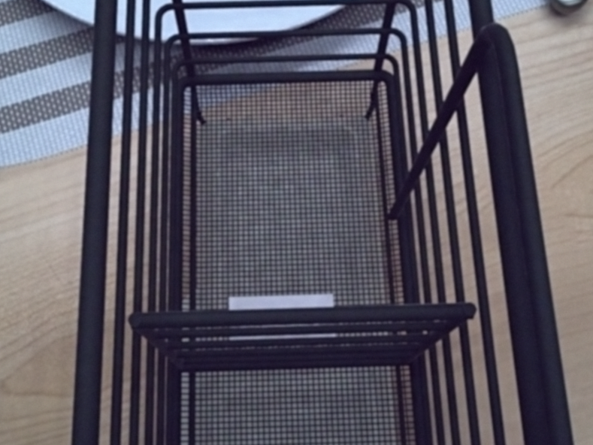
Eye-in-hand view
Of the two, the surface at x=530, y=250 and the black wire basket @ x=241, y=342, which is closest to the camera?
=> The surface at x=530, y=250 sits closer.
How far off is the surface at x=592, y=39 from whoever took this picture in m?
=> I'd say 0.300 m.
What is the distance between the camera and the surface at x=192, y=271 in m?
=> The depth is 0.241 m.
Length of the straight line joining the surface at x=530, y=250 and the black wire basket @ x=241, y=342 in m?
=> Somewhere around 0.089 m.
What's the depth to the surface at x=499, y=27 in m?
=> The surface at x=499, y=27 sits about 0.133 m away.
Let me know the depth of the surface at x=405, y=341. [m]
=> The camera is 0.188 m from the surface at x=405, y=341.
i need the depth for the surface at x=357, y=147
[m]
=> 0.263 m from the camera.
I'd like the distance from the camera to the surface at x=206, y=61. [m]
=> Roughly 0.246 m from the viewpoint.
